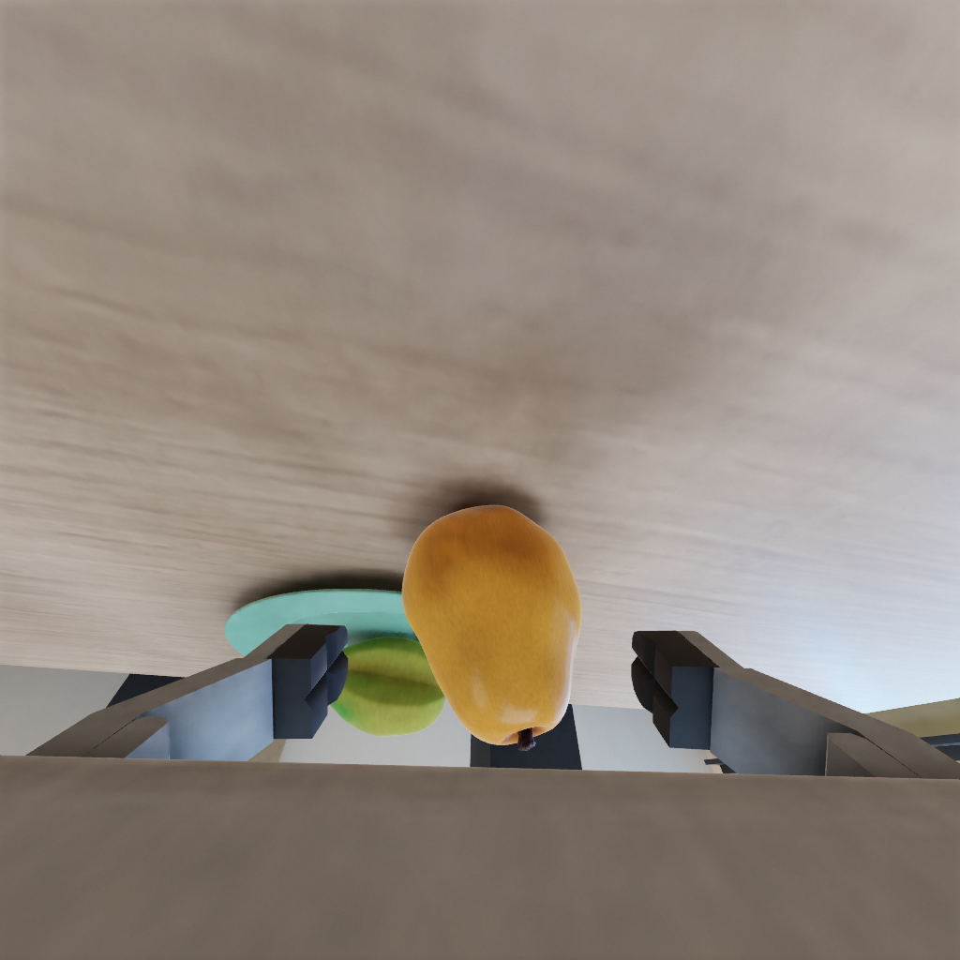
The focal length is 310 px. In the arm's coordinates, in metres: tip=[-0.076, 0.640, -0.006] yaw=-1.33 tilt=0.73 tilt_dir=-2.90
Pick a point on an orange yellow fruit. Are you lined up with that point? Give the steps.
Orange yellow fruit: at (491, 571)
Spot straight below the gripper: (488, 585)
Offset right in the picture ~ 0.001 m
Offset up in the picture ~ 0.002 m
Picture right, in the arm's axes = (cos(yaw), sin(yaw)) = (cos(-1.33), sin(-1.33)) = (0.238, -0.971)
Picture up, in the arm's axes = (-sin(yaw), cos(yaw)) = (0.971, 0.238)
Move = offset right * picture right + offset up * picture up = 0.001 * (0.238, -0.971) + 0.002 * (0.971, 0.238) = (0.002, 0.000) m
Goal = tip + move = (-0.076, 0.640) + (0.002, 0.000) = (-0.074, 0.640) m
Length of the move = sqrt(0.002**2 + 0.000**2) = 0.002 m
Lined up (within 0.02 m)? 0.002 < 0.02, so yes
